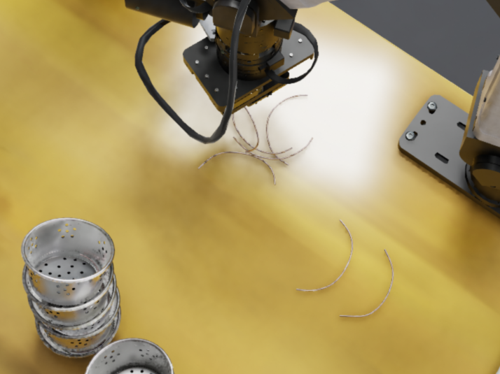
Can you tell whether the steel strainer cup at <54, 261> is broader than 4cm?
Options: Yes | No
Yes
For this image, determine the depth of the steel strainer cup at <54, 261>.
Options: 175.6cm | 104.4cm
104.4cm
